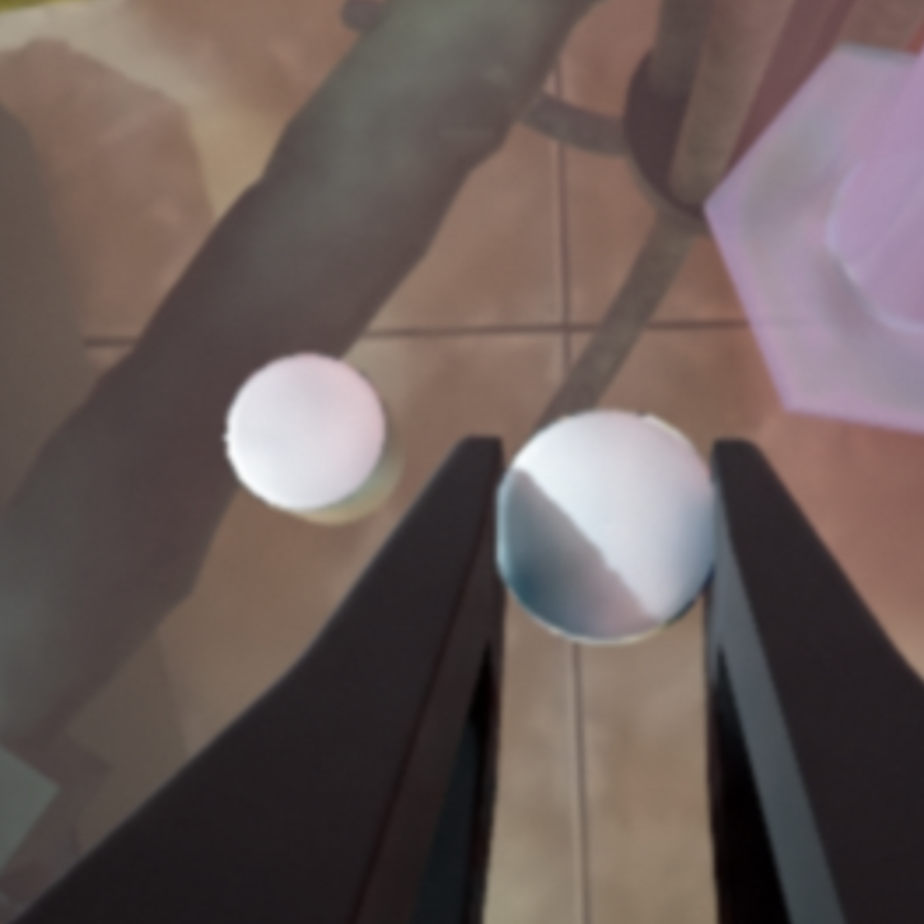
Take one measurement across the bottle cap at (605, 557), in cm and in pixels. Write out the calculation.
True size ≈ 1.7 cm
Opposite edges: (605, 409), (605, 644)
Size in the image = 644 − 409 = 235 px
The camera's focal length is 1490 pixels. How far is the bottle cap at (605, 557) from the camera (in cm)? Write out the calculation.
Distance from the camera = focal length × true size / size in the image = 1490 × 1.7 / 235 = 10.8 cm
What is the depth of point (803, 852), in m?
0.068
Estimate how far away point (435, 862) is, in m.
0.096
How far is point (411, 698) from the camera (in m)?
0.074
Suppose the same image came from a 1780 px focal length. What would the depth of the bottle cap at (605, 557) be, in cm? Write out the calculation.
Distance from the camera = focal length × true size / size in the image = 1780 × 1.7 / 235 = 12.9 cm
